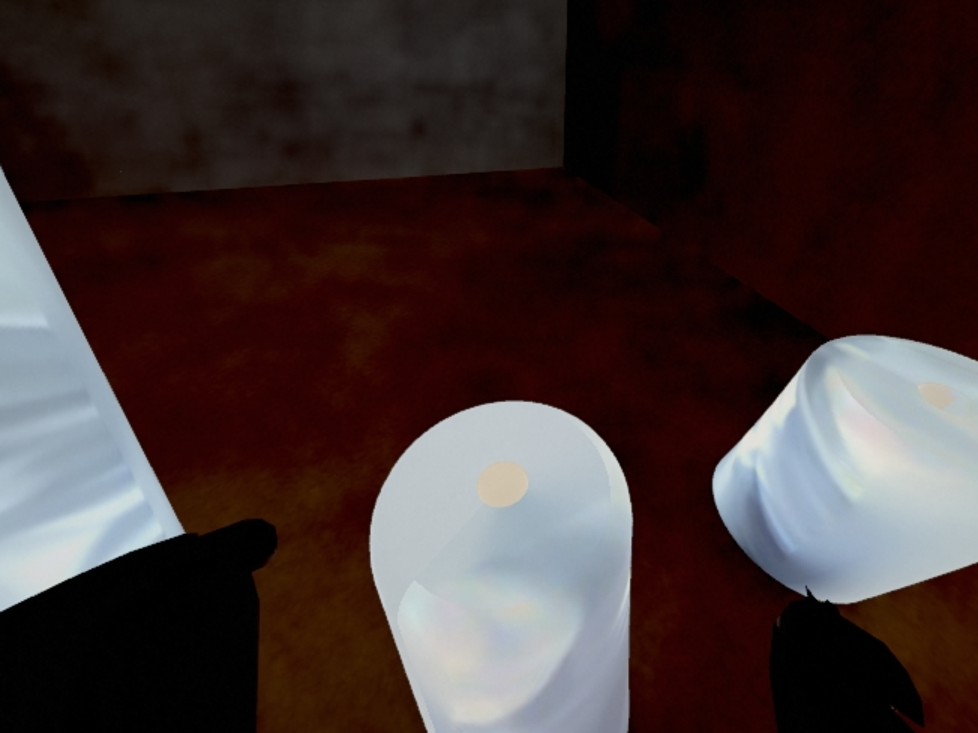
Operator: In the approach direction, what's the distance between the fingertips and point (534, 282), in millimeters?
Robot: 251 millimeters.
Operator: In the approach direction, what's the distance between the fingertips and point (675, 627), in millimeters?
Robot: 45 millimeters.
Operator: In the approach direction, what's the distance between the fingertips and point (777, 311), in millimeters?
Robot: 213 millimeters.
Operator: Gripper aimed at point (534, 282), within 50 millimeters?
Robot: No.
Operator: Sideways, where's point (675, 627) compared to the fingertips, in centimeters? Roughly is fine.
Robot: 5 centimeters right.
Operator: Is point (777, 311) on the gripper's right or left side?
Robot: Right.
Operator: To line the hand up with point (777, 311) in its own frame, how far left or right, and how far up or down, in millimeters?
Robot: 185 millimeters right and 82 millimeters up.
